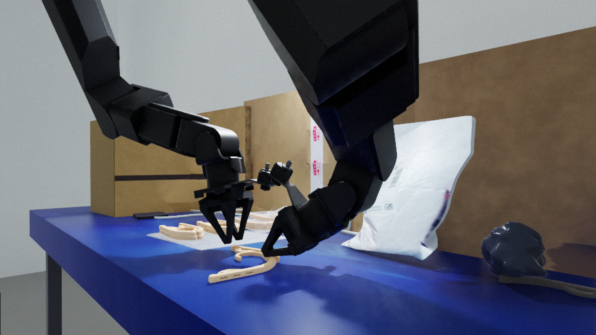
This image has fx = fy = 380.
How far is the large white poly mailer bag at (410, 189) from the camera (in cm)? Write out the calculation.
Physical span: about 26.3 cm
Edge pixels: (386, 252), (437, 119)
Apparent span = sqrt((437 - 386)^2 + (252 - 119)^2) = 142 px
Distance = focal length * physical span / apparent span = 380 * 26.3 / 142 = 70.4 cm
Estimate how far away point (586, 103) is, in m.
0.57
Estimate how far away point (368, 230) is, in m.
0.69
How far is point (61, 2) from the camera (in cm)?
68.8
